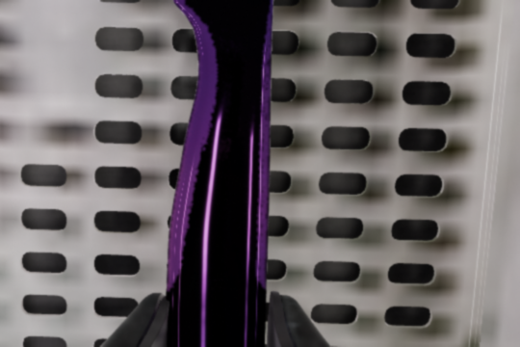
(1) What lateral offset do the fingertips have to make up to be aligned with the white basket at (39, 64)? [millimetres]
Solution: 37 millimetres left, more or less.
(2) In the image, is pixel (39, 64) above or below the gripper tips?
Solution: In the image, pixel (39, 64) is above the gripper tips.
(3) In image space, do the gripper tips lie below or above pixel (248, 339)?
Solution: The gripper tips appear above pixel (248, 339) in the photo.
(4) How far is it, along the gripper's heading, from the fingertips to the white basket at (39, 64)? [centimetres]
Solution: Looks like 3.4 centimetres.
